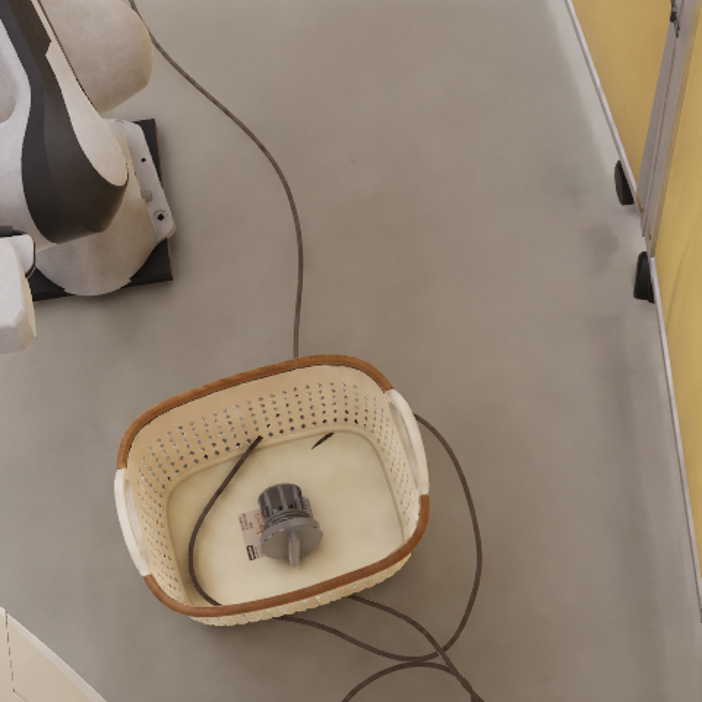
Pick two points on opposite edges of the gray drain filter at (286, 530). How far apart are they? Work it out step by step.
Physical size ≈ 7.8 cm
Edges: (264, 490), (300, 555)
Size in pixels = √((300 − 264)² + (555 − 490)²) = 74 px
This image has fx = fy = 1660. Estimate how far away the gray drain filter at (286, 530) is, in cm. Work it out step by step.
Distance = focal length × physical size ÷ size in pixels = 1660 × 7.8 ÷ 74 = 175.0 cm
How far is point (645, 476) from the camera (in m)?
1.730
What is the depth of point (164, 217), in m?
1.890
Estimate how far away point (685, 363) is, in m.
1.577
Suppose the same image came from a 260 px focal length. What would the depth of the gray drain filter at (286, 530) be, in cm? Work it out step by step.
Distance = focal length × physical size ÷ size in pixels = 260 × 7.8 ÷ 74 = 27.4 cm
